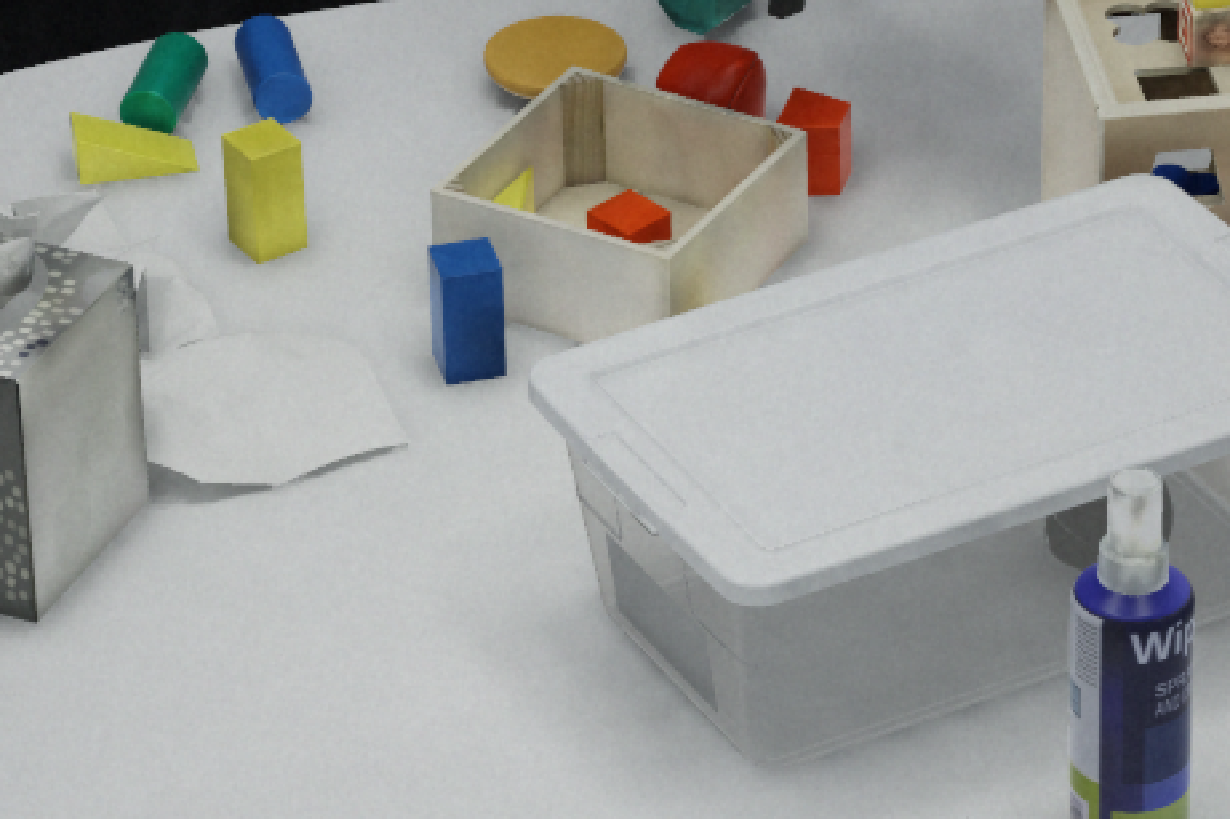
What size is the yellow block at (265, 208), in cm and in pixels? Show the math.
Real size ~ 6.7 cm
Edges: (260, 122), (269, 261)
Size in the image = sqrt((269 - 260)**2 + (261 - 122)**2) = 139 px
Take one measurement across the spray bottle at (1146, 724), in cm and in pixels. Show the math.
Real size ~ 5.0 cm
Edges: (1069, 723), (1191, 725)
Size in the image = sqrt((1191 - 1069)**2 + (725 - 723)**2) = 122 px
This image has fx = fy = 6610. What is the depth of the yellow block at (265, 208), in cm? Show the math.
Distance = focal length * real size / size in the image = 6610 * 6.7 / 139 = 318.6 cm
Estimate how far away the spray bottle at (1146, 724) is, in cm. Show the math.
Distance = focal length * real size / size in the image = 6610 * 5.0 / 122 = 270.9 cm
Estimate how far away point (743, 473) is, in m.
2.817
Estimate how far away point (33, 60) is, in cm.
475.4
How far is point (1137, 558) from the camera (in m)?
2.684
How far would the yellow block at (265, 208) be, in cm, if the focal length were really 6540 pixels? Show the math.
Distance = focal length * real size / size in the image = 6540 * 6.7 / 139 = 315.2 cm
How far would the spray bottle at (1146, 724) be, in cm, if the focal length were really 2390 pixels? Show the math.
Distance = focal length * real size / size in the image = 2390 * 5.0 / 122 = 98.0 cm
